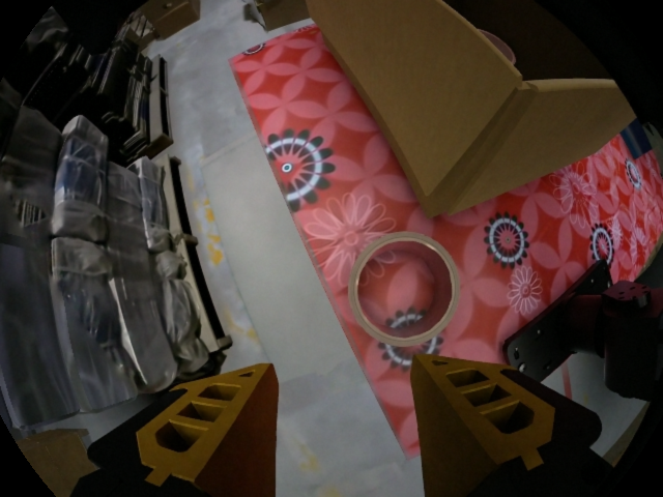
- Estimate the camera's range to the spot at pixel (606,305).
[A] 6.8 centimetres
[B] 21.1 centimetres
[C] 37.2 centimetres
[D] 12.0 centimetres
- [D]
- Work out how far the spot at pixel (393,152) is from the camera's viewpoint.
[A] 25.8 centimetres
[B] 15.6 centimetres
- [A]
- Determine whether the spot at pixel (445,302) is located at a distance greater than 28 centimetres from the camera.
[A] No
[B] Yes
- [A]
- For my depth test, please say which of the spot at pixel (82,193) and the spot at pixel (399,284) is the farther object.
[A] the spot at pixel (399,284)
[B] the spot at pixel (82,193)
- [B]
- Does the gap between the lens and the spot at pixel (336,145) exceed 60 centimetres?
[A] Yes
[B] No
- [B]
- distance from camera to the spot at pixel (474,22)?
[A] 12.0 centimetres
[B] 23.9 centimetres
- [B]
